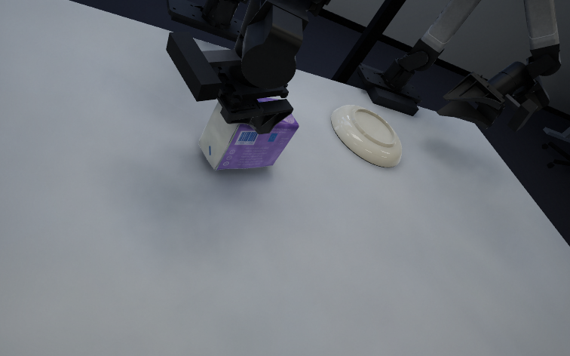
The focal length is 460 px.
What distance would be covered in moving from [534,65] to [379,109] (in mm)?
349

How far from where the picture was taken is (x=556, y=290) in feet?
3.17

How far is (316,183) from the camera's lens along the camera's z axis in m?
0.81

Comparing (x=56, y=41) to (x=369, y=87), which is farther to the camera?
(x=369, y=87)

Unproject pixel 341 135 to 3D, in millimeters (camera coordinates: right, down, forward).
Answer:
(117, -87, 947)

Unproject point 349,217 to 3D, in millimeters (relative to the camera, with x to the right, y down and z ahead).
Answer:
(110, 67, 786)

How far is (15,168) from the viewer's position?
53.5 centimetres

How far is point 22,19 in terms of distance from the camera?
71.9cm

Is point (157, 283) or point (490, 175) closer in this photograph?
point (157, 283)

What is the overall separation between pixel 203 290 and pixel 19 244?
0.662 ft

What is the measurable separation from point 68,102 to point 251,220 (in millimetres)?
305

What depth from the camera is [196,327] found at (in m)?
0.51

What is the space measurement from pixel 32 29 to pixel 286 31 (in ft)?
1.57

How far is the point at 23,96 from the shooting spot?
614mm

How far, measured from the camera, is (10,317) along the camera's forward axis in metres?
0.43

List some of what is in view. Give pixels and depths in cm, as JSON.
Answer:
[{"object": "white plate", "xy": [363, 131], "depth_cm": 94.8}]

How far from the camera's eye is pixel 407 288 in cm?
73.4

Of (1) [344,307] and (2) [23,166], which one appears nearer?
(2) [23,166]
